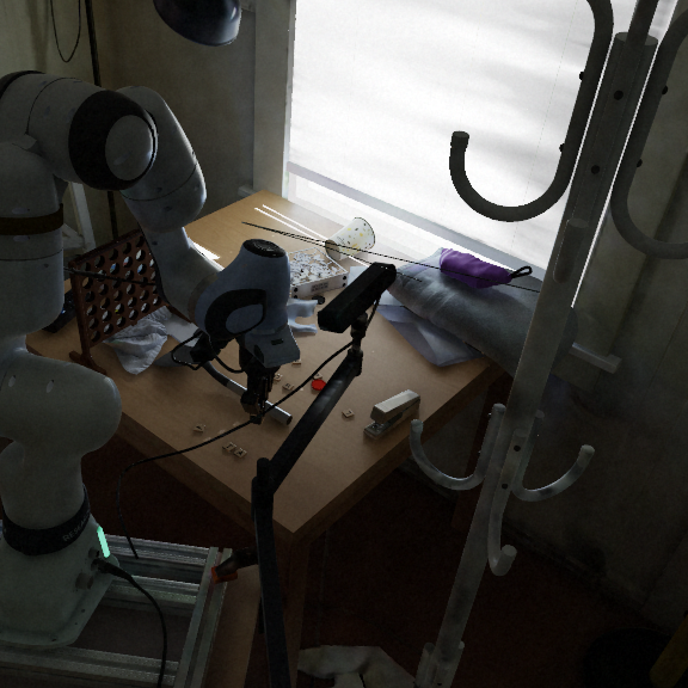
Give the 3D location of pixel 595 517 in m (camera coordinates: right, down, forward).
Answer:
(0.669, 0.468, 2.129)

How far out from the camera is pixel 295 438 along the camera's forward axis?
102.6cm

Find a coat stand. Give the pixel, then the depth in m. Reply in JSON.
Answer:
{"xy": [438, 661], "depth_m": 1.389}

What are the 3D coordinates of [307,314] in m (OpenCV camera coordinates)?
(-0.085, -0.063, 1.839)

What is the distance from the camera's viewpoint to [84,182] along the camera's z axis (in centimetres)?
88.6

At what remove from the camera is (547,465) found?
2157mm

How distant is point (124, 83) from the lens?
2.58 metres

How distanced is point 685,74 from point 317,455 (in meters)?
0.96

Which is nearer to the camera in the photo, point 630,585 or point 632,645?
point 632,645

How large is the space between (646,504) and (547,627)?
0.42 metres

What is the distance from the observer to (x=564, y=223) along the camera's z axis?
0.89 meters

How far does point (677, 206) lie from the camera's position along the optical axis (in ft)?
5.47

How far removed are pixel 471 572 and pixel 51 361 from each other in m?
0.70

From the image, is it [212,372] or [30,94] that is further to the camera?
[212,372]

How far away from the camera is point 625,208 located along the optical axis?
86.9 cm

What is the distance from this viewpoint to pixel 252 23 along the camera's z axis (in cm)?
215.6

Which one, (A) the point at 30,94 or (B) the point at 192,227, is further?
(B) the point at 192,227

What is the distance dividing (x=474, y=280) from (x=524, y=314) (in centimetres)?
13.1
